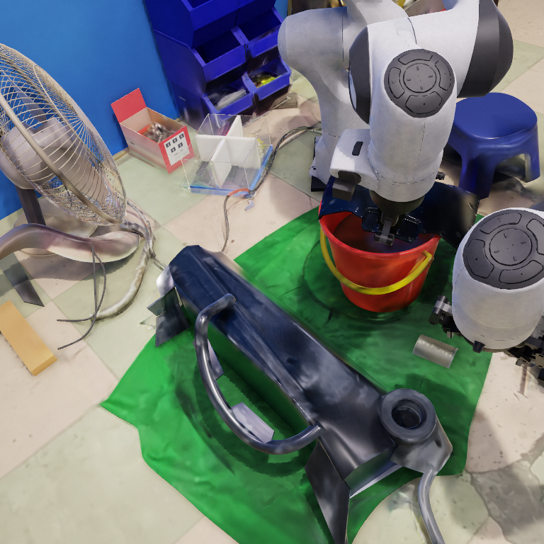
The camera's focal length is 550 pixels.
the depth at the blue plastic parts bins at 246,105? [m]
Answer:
1.453 metres
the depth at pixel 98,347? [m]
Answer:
1.078 metres
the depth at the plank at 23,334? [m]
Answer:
1.101 metres
